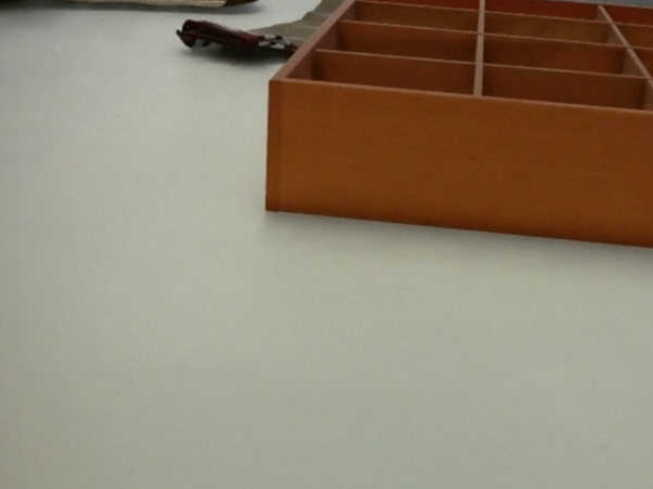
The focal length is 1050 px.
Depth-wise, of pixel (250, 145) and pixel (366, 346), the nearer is pixel (366, 346).
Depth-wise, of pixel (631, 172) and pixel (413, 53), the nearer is pixel (631, 172).
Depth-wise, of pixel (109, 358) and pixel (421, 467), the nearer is pixel (421, 467).
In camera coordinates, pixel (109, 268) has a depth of 0.397 metres.
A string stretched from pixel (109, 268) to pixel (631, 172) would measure 0.215 metres.
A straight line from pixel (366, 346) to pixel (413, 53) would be 0.290 metres long.
